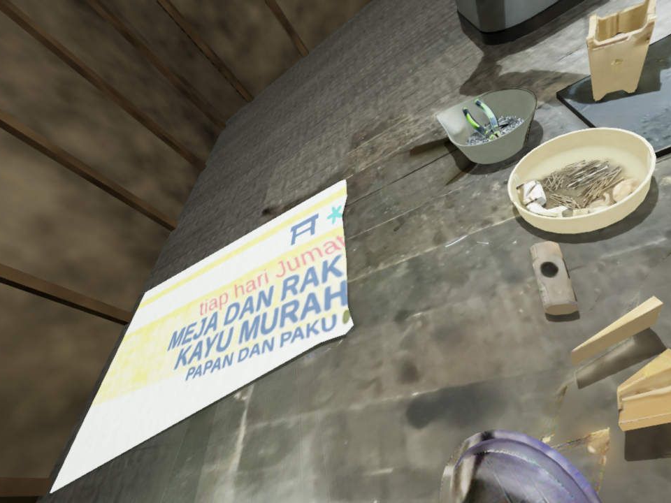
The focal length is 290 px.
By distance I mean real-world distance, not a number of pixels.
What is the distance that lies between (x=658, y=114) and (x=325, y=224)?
0.942 meters

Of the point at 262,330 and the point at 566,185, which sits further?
the point at 262,330

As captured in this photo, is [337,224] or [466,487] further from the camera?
[337,224]

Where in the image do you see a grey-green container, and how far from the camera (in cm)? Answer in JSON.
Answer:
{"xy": [518, 106], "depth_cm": 82.6}

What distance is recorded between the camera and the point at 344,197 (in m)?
1.179

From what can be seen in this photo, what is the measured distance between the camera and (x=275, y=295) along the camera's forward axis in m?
1.077

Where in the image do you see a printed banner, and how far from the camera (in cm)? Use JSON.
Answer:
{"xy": [249, 335], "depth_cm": 104.1}

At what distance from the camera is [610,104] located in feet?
2.277

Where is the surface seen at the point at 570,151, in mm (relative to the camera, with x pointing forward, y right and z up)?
(685, 561, 243)

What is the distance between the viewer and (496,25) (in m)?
1.008

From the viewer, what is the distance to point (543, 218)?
0.596 meters

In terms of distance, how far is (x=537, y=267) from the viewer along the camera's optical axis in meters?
0.566

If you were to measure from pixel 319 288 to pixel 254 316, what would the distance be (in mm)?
301

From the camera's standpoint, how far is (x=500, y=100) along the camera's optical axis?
2.796ft

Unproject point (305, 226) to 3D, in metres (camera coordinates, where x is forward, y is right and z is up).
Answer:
(1.228, -0.137, 0.108)

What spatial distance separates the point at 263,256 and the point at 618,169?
1.173m

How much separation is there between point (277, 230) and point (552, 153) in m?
1.040

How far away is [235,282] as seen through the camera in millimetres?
1314

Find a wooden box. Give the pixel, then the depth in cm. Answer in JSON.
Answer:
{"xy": [623, 66], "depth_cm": 63.8}

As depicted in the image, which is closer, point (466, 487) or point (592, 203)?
point (466, 487)
